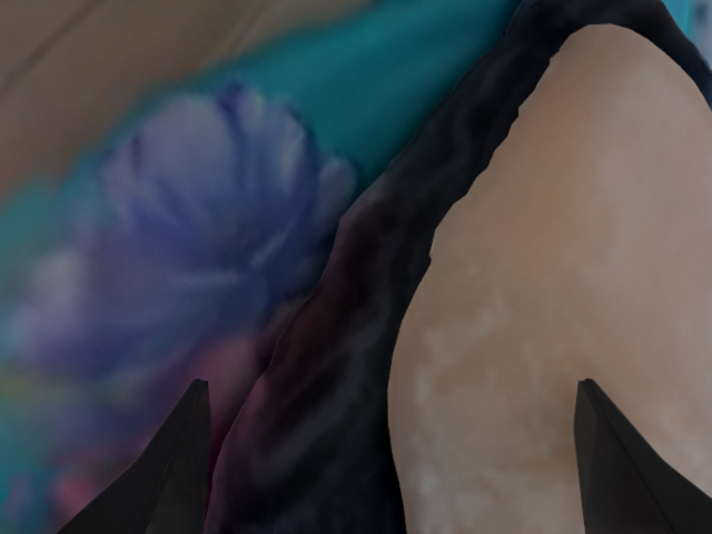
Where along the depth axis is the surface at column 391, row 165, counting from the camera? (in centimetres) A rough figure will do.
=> Looks like 25 cm.
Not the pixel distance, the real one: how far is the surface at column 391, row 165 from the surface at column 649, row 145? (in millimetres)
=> Looks like 72 mm.
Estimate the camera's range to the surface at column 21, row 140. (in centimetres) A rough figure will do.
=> The camera is 19 cm from the surface at column 21, row 140.
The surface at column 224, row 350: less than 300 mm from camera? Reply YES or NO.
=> YES
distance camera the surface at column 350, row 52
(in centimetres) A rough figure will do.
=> It's 24 cm away.
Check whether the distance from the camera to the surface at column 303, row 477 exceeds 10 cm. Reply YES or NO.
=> YES
